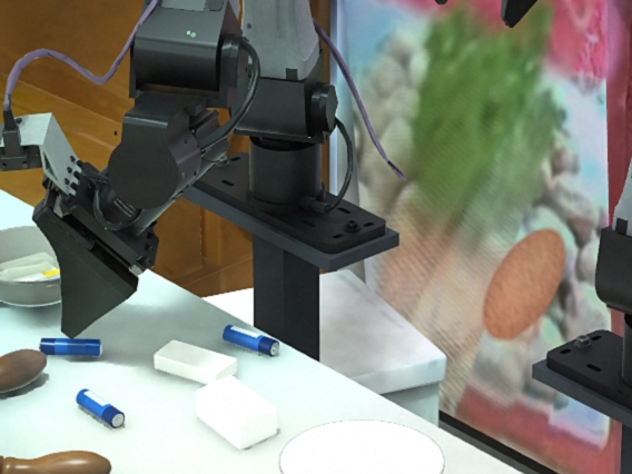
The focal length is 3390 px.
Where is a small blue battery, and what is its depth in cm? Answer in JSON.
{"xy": [52, 343], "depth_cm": 274.0}
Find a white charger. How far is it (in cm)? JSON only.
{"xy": [248, 416], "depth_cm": 261.1}
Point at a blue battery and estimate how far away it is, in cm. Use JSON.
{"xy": [229, 335], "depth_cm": 276.1}
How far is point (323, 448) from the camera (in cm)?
253.5
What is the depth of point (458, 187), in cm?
352.6
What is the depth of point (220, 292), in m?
3.580
